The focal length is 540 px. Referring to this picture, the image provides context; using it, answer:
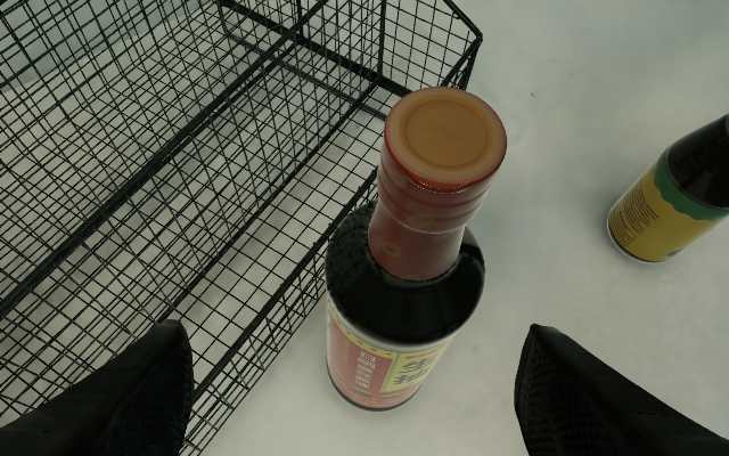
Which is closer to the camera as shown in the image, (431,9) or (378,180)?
(378,180)

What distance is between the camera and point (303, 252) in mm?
386

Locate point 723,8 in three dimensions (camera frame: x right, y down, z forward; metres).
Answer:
(0.361, -0.220, 0.538)

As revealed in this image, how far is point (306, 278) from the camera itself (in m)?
0.377

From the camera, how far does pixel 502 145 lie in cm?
13.3

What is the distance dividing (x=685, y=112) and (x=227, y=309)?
0.420 m

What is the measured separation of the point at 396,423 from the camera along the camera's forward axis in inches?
13.19

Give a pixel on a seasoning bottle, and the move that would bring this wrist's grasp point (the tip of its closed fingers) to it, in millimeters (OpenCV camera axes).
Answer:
(400, 308), offset (14, -1, 67)

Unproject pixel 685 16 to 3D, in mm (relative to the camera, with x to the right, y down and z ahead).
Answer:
(316, -209, 529)

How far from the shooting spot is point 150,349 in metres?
0.099

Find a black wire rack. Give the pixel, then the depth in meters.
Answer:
(136,181), 0.227 meters

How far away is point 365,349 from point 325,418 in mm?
142

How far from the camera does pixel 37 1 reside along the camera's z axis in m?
0.401

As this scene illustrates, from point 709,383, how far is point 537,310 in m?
0.120

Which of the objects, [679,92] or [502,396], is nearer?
[502,396]

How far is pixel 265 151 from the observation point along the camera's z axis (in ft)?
1.394

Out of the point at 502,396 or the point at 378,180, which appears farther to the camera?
the point at 502,396

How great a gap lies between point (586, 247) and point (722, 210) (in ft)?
0.318

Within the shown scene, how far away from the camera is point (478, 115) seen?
0.450 ft
